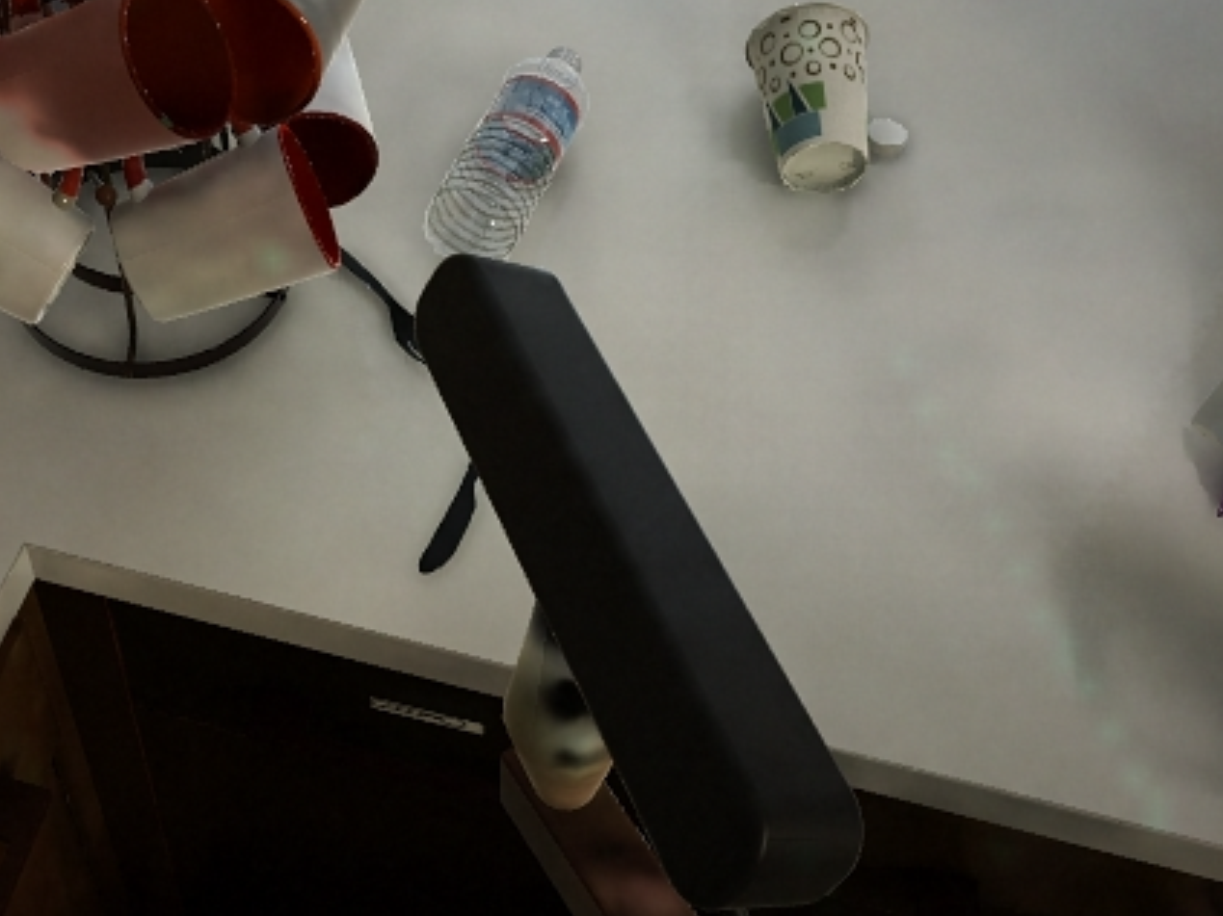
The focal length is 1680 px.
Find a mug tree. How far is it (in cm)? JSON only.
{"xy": [85, 108], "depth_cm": 82.3}
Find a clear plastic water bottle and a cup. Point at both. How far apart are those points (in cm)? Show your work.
Clear plastic water bottle: pixel (556, 102), depth ~ 115.0 cm
Cup: pixel (805, 41), depth ~ 117.0 cm
Difference across the image ~ 18.0 cm
Depth difference = 117.0 - 115.0 = 2.0 cm
Distance = sqrt(difference across the image**2 + depth difference**2) = sqrt(18.0**2 + 2.0**2) = 18.1 cm
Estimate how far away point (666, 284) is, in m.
1.126
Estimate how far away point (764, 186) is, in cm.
118.5
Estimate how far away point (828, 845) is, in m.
0.317
